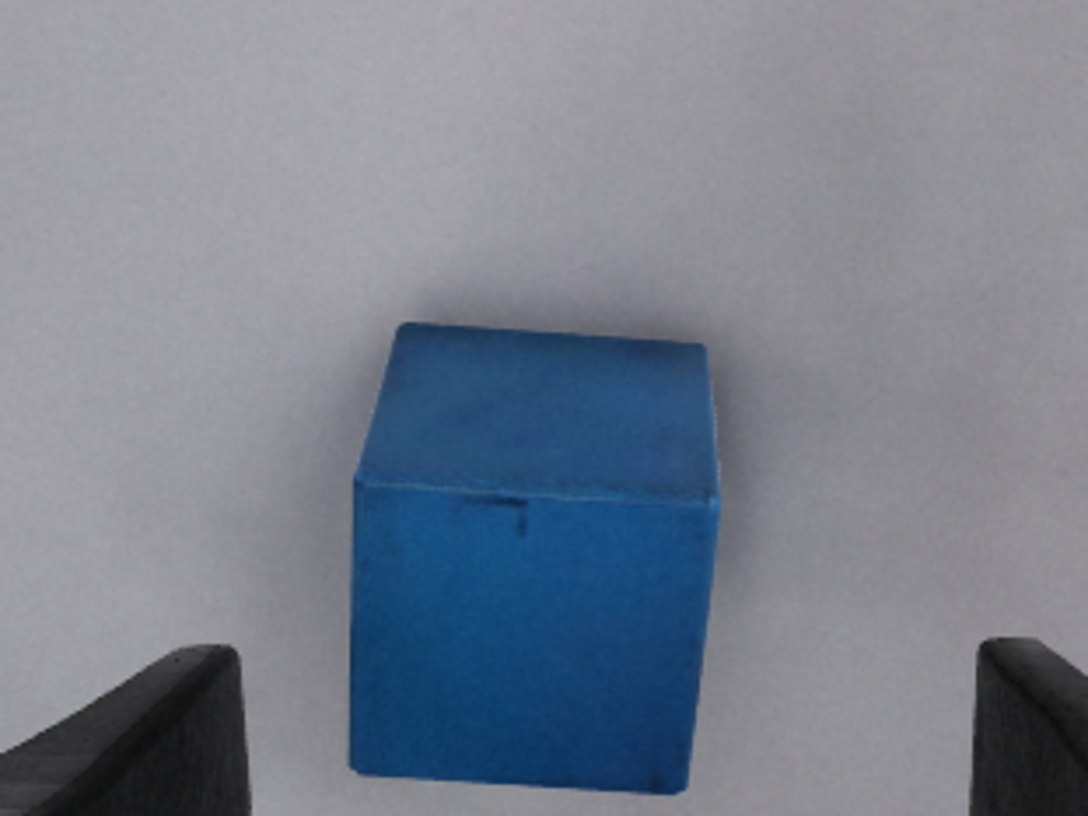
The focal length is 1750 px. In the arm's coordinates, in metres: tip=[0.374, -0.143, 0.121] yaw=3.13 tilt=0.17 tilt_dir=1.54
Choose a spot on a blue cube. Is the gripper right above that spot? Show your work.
Blue cube: pixel (561, 646)
Where the gripper would land: (627, 330)
Gap right in the image ≈ -0.009 m
Gap up in the image ≈ -0.025 m
Image right, in the arm's axes = (cos(yaw), sin(yaw)) = (cos(3.13), sin(3.13)) = (-1.000, 0.012)
Image up, in the arm's axes = (-sin(yaw), cos(yaw)) = (-0.012, -1.000)
Move = gap right × image right + gap up × image up = -0.009 × (-1.000, 0.012) + (-0.025) × (-0.012, -1.000) = (0.009, 0.025) m
New position = tip + move = (0.374, -0.143) + (0.009, 0.025) = (0.383, -0.118) m
Length of the move = √(0.009² + 0.025²) = 0.027 m
Lined up (within 0.02 m)? 0.027 ≥ 0.02, so no
